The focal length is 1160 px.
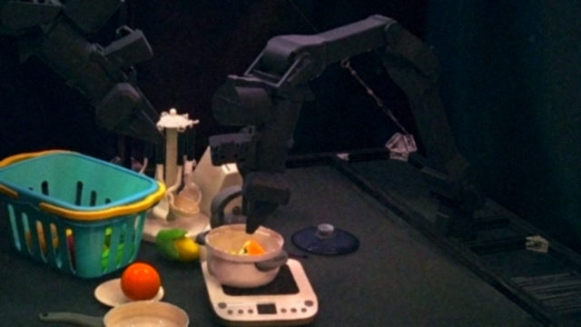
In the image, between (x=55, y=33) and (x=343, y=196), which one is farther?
(x=343, y=196)

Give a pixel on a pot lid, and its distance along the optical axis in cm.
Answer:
(322,240), 193.8 cm

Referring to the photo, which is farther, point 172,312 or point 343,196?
point 343,196

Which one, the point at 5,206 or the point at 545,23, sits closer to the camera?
the point at 5,206

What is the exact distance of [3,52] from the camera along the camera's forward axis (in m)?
2.014

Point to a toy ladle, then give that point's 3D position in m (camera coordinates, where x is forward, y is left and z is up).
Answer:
[180,204], at (1.961, 0.186, -0.070)

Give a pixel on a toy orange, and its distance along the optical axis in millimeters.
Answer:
[149,289], 1670 millimeters

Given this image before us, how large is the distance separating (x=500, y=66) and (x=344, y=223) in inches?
16.29

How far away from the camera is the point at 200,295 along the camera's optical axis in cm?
174.2

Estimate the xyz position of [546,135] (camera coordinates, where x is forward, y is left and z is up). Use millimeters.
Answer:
(2079, -458, 50)

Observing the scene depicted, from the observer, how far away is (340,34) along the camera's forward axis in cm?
168.0

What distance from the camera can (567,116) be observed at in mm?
2027

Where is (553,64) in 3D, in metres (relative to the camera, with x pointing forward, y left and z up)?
(2.069, -0.469, 0.177)

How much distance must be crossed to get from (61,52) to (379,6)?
0.941 m

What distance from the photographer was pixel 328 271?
1855 millimetres

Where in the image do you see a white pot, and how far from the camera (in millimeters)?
[251,271], 1677 millimeters

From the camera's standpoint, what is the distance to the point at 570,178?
2065 millimetres

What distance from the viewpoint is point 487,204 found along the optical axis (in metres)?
2.140

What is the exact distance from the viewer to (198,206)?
2.032 meters

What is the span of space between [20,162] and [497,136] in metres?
0.881

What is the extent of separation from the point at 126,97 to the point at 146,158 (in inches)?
18.62
